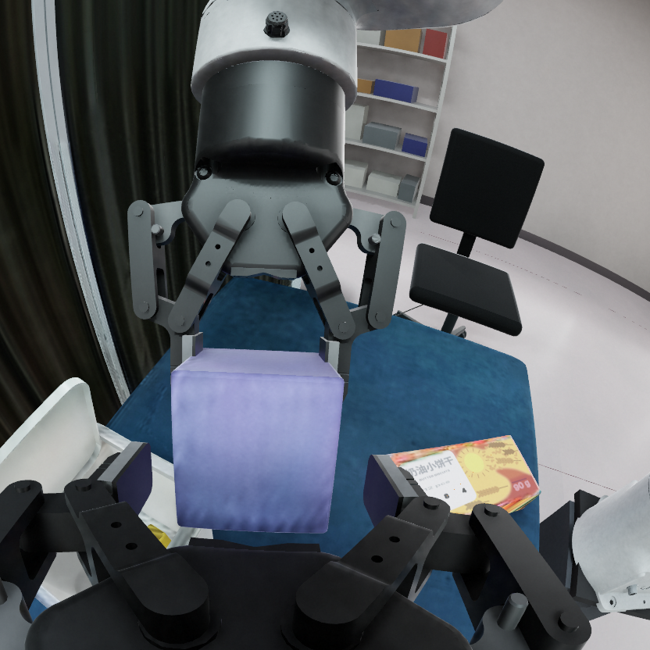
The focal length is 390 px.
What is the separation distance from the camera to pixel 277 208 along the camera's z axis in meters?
0.178

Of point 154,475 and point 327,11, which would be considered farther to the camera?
point 154,475

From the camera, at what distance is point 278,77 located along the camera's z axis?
5.83 inches

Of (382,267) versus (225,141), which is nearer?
(225,141)

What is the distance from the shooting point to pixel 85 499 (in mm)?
80

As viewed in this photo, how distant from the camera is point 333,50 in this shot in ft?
0.501

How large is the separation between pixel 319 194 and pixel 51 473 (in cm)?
24.8

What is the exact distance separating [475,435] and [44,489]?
53.7 cm

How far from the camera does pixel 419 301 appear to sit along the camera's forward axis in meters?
1.335

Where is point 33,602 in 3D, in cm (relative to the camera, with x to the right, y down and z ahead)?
(-30.2, 28.4, 24.2)

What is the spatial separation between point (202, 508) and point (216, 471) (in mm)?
20

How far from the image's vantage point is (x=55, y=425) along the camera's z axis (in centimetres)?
18.9

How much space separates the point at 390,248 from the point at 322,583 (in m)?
0.158

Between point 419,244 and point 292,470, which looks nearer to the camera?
point 292,470

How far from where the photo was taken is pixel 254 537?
366mm

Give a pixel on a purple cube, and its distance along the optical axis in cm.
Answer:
(239,422), 14.5 cm

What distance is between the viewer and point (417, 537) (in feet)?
0.249

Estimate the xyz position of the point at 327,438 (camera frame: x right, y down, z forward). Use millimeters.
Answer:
(2, 46, 151)
